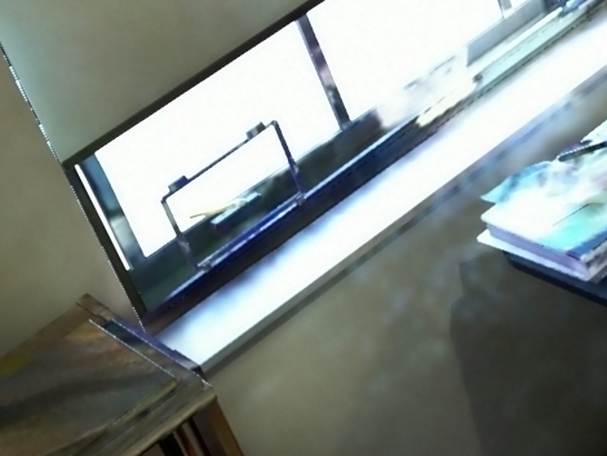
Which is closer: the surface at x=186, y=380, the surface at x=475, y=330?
the surface at x=186, y=380

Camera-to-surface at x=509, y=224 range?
2.33 m

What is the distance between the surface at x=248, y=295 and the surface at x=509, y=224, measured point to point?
0.39 m

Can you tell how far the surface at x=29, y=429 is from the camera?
1.90 m

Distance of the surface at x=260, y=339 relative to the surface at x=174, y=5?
0.49 m

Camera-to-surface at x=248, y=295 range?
2.41 m

